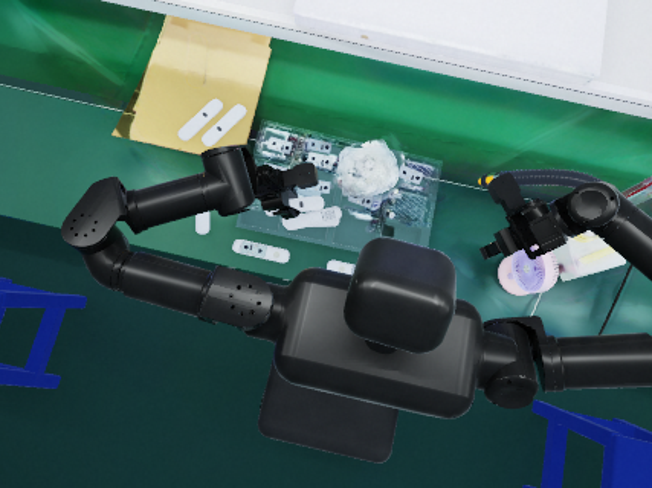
What is the Euclidean distance between the white remote back cover at pixel (185, 131) and the tan cardboard sheet at pixel (217, 69)?
(a) 0.4 meters
(b) 0.2 meters
Answer: (b) 0.2 meters
Estimate the real-world distance between point (228, 92) and the case at pixel (335, 215).
(a) 1.5 meters
(b) 0.8 meters
(c) 0.5 meters
Answer: (c) 0.5 meters
ok so point (125, 264) and the case at pixel (335, 215), which one is further away from the camera in this shot
(a) the case at pixel (335, 215)
(b) point (125, 264)
Answer: (a) the case at pixel (335, 215)
If I'm looking through this camera, how far away is the white remote back cover at pixel (185, 131)?
(a) 6.2 meters
(b) 0.6 meters
(c) 1.3 meters
(d) 2.9 meters
Answer: (c) 1.3 meters
Is it the tan cardboard sheet at pixel (217, 69) or point (599, 38) that's closer to the camera?
(a) point (599, 38)
(b) the tan cardboard sheet at pixel (217, 69)
Answer: (a) point (599, 38)
